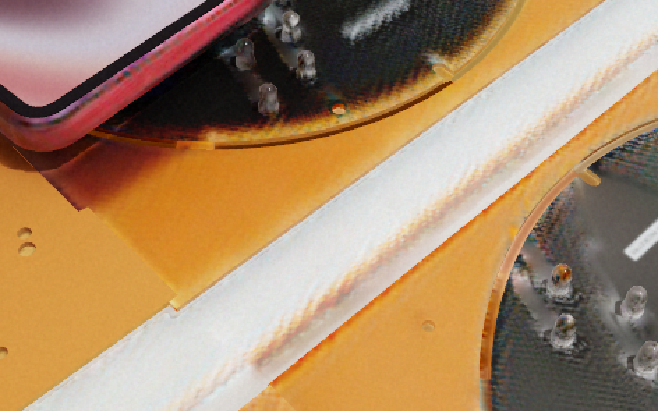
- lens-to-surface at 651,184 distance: 286 millimeters.
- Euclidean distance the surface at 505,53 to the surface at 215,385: 126 millimeters.
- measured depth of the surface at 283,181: 284 millimeters.
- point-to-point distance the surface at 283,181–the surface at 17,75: 69 millimeters.
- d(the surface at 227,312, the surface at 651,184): 114 millimeters.
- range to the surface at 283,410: 246 millimeters.
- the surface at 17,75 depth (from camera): 279 millimeters.
